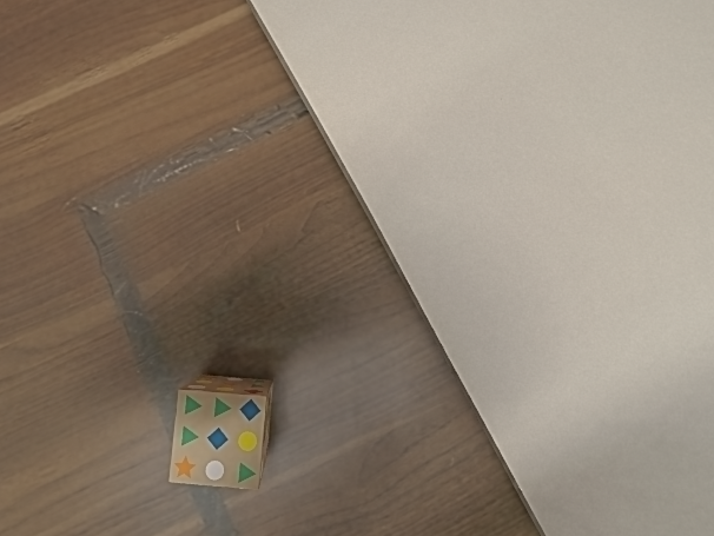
Width of the cube greater than 1.1 in?
a: Yes
b: No
a: Yes
Estimate depth: the cube.
a: 4.6 in
b: 9.7 in
c: 2.2 in
d: 1.0 in
b: 9.7 in
